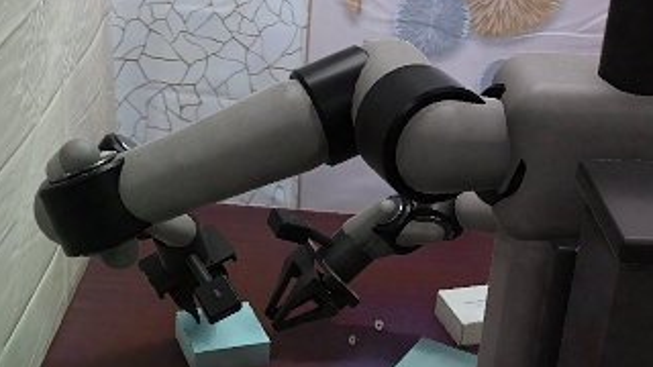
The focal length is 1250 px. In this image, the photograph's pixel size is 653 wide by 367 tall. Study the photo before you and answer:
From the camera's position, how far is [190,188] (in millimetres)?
1021

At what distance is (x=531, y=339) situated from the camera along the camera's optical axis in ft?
3.30

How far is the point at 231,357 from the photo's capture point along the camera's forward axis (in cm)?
147.4

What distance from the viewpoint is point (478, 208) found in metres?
1.41

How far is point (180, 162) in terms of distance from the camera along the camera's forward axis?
1017 millimetres

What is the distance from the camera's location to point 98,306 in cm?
159.5

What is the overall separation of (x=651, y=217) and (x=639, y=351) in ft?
0.30

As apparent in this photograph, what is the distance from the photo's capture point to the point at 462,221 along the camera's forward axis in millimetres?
1428

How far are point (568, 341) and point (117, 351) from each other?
2.354 feet

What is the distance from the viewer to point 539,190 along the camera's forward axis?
3.137 feet

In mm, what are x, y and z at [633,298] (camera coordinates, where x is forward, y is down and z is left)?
(835, 77, -203)

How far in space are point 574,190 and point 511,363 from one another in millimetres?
159

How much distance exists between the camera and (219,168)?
101.8cm

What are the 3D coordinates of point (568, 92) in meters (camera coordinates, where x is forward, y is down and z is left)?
(0.938, -0.067, -0.179)

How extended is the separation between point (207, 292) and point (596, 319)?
1.961 feet

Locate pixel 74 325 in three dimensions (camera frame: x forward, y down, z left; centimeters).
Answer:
(155.3, 17.7, 31.6)

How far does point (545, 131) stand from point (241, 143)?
245 mm
